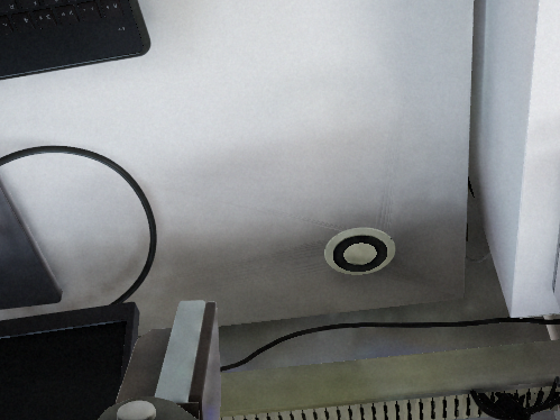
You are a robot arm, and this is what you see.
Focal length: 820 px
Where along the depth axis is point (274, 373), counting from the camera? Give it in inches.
36.1 inches

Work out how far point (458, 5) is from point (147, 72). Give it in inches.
11.0 inches

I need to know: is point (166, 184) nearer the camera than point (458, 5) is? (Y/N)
N

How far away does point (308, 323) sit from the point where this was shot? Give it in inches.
41.0 inches

